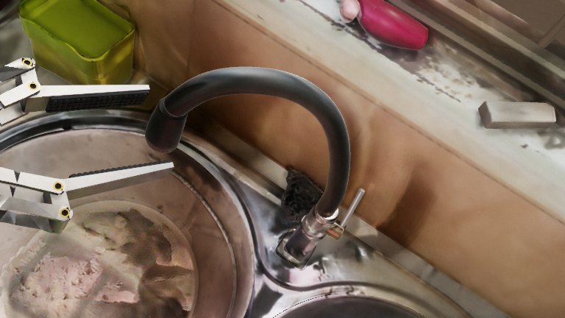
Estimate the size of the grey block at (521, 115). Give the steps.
True span ≈ 7.5 cm
Edges: (479, 114), (555, 116)
Apparent span = sqrt((555 - 479)^2 + (116 - 114)^2) = 76 px
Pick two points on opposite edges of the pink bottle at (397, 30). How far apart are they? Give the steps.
True span ≈ 7.3 cm
Edges: (360, 8), (423, 46)
Apparent span = sqrt((423 - 360)^2 + (46 - 8)^2) = 74 px
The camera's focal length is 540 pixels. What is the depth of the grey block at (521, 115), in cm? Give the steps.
Depth = focal length * true span / apparent span = 540 * 7.5 / 76 = 53.3 cm
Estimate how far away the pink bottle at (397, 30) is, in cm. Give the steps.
Depth = focal length * true span / apparent span = 540 * 7.3 / 74 = 53.3 cm
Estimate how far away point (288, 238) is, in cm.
70.2
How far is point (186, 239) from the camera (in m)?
0.762
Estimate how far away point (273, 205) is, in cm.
72.3
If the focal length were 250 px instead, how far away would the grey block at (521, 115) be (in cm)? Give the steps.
Depth = focal length * true span / apparent span = 250 * 7.5 / 76 = 24.7 cm
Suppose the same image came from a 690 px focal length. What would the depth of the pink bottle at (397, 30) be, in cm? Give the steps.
Depth = focal length * true span / apparent span = 690 * 7.3 / 74 = 68.1 cm
